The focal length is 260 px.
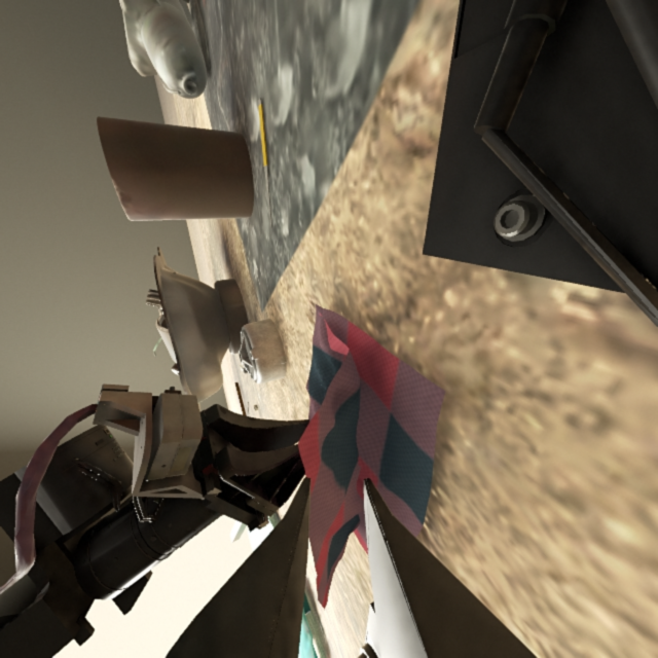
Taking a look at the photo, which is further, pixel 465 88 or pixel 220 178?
pixel 220 178

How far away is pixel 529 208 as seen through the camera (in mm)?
73

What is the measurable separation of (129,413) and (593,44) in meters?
0.262

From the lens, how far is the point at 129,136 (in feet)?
0.944

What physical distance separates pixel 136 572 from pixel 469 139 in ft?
1.113

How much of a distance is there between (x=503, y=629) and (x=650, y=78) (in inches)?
4.00

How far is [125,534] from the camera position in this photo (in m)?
0.201

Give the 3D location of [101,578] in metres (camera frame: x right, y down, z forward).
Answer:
(-0.168, 0.184, 0.192)

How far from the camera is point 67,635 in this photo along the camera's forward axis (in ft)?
0.564

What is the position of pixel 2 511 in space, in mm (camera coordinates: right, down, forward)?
(-230, 129, 184)

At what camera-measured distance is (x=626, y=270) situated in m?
0.060

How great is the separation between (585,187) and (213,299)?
636 mm

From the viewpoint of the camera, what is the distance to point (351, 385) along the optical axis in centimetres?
18.5

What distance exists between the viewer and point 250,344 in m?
0.389

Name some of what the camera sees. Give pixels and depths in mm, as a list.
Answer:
- brown metal tube [162,171]: 304 mm
- flanged metal housing [204,329]: 557 mm
- silver starter motor housing [153,50]: 410 mm

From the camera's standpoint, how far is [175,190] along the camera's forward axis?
1.048 feet

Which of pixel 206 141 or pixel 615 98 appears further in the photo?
pixel 206 141

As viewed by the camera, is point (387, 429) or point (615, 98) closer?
point (615, 98)
